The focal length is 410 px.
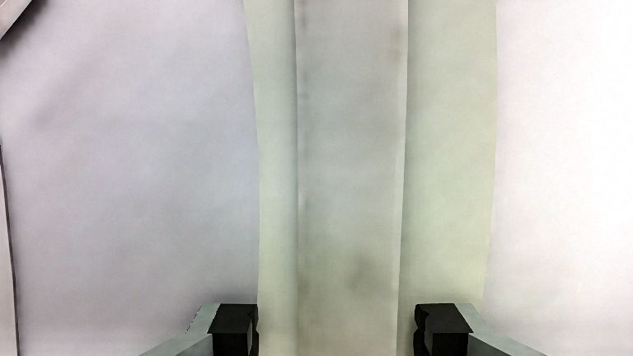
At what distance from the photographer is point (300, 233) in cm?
10.8

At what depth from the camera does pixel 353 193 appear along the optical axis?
0.346ft

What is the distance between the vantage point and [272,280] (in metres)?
0.12

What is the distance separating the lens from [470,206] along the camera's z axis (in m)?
0.11

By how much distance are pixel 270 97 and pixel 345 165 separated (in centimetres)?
2.6

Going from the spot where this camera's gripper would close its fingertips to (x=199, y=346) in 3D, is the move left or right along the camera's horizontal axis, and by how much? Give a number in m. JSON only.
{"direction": "left", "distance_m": 0.032}

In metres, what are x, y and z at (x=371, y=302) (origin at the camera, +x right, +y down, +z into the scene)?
(0.015, 0.034, 0.110)

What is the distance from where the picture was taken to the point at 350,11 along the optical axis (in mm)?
98

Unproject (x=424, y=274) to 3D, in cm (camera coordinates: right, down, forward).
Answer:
(3.0, 2.7, 11.4)

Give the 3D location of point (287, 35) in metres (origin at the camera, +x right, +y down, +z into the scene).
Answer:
(-0.007, -0.036, 0.103)

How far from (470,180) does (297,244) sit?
0.05 meters

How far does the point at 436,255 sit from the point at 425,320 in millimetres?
19

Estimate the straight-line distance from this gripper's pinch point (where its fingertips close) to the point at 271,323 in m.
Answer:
0.02

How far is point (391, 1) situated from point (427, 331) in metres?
0.08

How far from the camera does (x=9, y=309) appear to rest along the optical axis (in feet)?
0.38

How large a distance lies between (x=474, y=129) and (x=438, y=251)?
0.113 ft

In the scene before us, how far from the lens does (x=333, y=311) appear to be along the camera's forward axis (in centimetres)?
11.1

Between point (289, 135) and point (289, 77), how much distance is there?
15 millimetres

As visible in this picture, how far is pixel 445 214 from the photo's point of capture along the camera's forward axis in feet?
0.36

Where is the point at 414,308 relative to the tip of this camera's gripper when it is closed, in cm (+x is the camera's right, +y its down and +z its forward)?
(2.2, -0.4, 0.0)

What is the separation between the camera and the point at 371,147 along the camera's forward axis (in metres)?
0.10
